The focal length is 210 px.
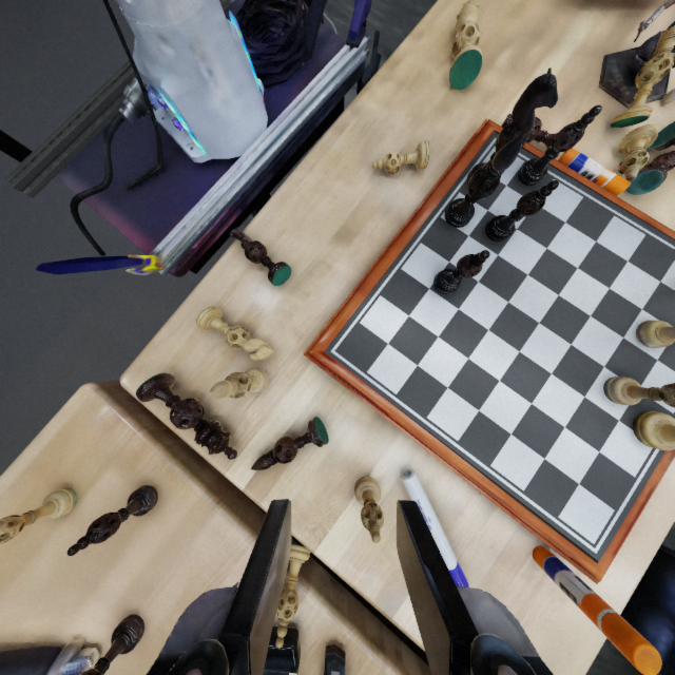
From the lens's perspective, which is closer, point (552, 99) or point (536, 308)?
point (552, 99)

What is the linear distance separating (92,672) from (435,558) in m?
0.365

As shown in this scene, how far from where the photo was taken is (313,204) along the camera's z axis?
0.277 meters

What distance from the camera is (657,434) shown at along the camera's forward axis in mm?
206

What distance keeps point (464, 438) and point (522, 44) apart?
533 mm

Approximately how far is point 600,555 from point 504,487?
106 millimetres

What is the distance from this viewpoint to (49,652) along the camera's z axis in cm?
22.0

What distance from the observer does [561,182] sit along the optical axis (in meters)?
0.250

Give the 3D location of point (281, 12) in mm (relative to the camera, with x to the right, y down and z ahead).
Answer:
(-105, -605, 393)

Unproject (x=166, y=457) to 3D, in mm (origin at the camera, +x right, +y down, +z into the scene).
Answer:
(-201, 140, 248)

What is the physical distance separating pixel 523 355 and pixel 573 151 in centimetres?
25.7

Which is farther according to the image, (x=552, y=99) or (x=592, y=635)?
(x=592, y=635)

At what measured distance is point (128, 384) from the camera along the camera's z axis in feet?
0.848

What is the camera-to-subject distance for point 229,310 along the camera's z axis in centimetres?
26.5

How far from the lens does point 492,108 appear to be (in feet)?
0.936

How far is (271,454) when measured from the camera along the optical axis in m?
0.229

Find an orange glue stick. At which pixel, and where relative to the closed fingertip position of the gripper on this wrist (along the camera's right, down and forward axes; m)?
(579,596), offset (0.206, 0.153, 0.099)

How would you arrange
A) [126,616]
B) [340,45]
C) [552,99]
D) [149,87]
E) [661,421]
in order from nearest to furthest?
1. [552,99]
2. [661,421]
3. [126,616]
4. [149,87]
5. [340,45]
